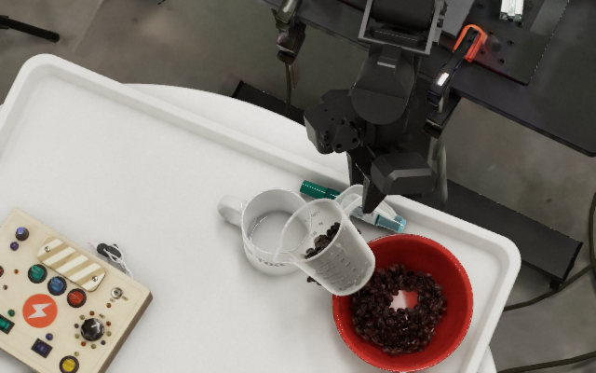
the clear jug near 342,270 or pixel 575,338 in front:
The clear jug near 342,270
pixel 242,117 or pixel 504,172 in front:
Pixel 242,117
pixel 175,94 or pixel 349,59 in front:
Pixel 175,94
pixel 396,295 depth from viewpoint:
2.31 metres
